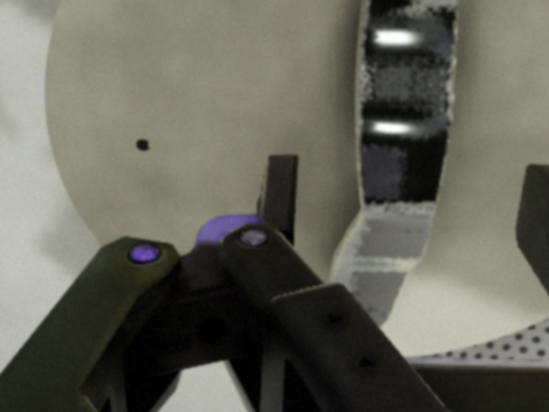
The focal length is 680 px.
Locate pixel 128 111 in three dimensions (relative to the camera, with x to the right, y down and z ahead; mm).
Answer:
(-43, -28, 196)

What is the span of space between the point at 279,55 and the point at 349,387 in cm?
11.6

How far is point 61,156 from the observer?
0.687ft

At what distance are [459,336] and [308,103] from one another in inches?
4.71

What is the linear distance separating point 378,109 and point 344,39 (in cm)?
2.2

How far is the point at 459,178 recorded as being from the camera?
208 mm

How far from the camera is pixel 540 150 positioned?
201 millimetres

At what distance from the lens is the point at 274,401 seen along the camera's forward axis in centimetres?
10.7

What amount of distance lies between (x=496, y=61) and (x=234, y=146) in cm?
7.9

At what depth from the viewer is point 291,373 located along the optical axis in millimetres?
101

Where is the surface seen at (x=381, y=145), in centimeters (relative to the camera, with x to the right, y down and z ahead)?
(2.8, -1.6, 17.4)

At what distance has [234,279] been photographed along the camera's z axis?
0.380ft

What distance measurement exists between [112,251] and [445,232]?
0.135 m

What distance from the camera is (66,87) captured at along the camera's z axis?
19.3 cm

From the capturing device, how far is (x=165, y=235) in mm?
229

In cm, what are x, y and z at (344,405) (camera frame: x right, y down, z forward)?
(0.8, 2.3, 8.3)

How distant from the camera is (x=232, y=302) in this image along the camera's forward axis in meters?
0.119
